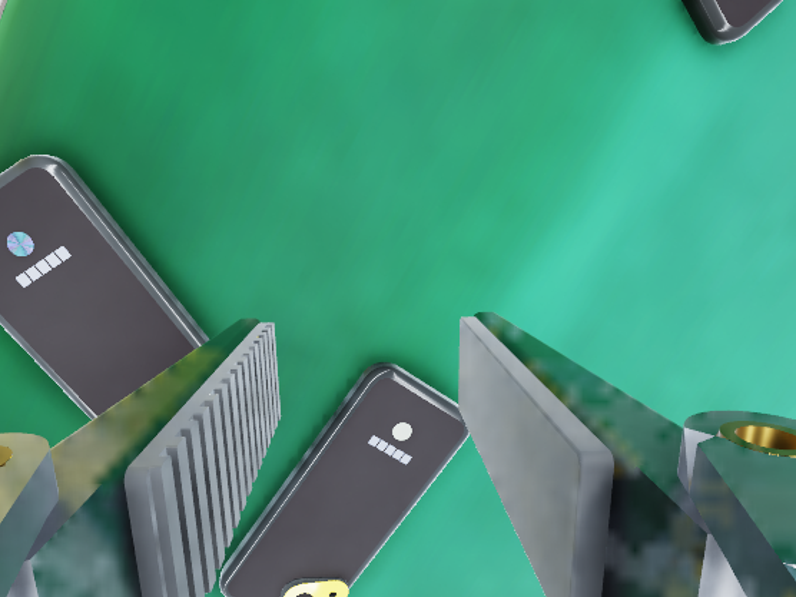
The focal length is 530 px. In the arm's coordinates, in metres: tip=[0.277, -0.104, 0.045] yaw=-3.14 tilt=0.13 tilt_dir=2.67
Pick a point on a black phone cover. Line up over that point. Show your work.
Black phone cover: at (82, 325)
Going straight down, the gripper lands at: (339, 288)
Error right in the picture ≈ -0.082 m
Error up in the picture ≈ -0.006 m
Picture right, in the arm's axes = (cos(yaw), sin(yaw)) = (cos(-3.14), sin(-3.14)) = (-1.000, -0.002)
Picture up, in the arm's axes = (-sin(yaw), cos(yaw)) = (0.002, -1.000)
Move = error right × picture right + error up × picture up = -0.082 × (-1.000, -0.002) + (-0.006) × (0.002, -1.000) = (0.082, 0.006) m
Goal = tip + move = (0.277, -0.104) + (0.082, 0.006) = (0.359, -0.098) m
Length of the move = √(0.082² + 0.006²) = 0.082 m
Lined up to begin with (within 0.02 m)? 0.082 ≥ 0.02, so no
